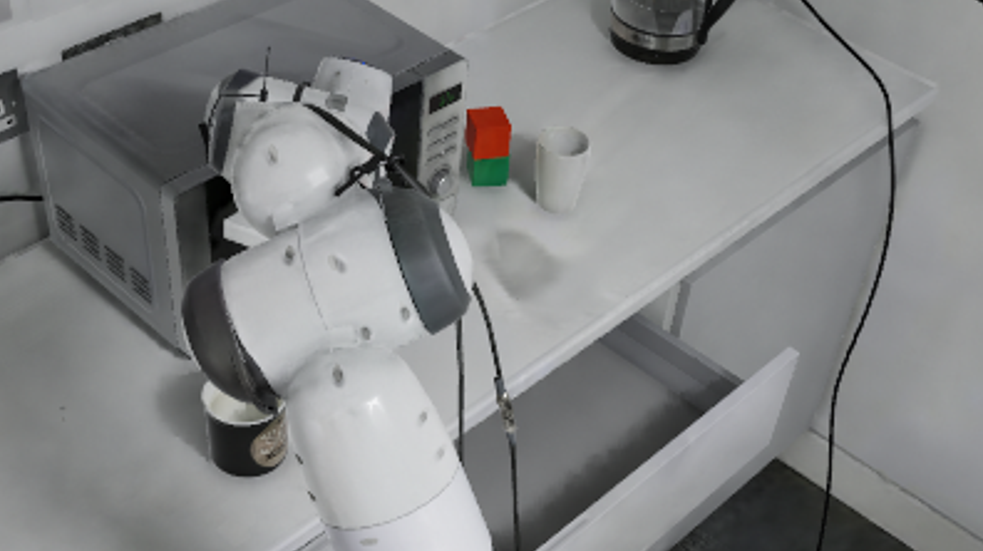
will need to grip the white cup, how wide is it
Report lengths in meters. Leave out the unit.
0.06
How long is the white cup from one end to the other? Report lengths in meters. Leave out the unit.
0.11
Does the white cup or the kettle at pixel (681, 6) sit farther from the camera?
kettle
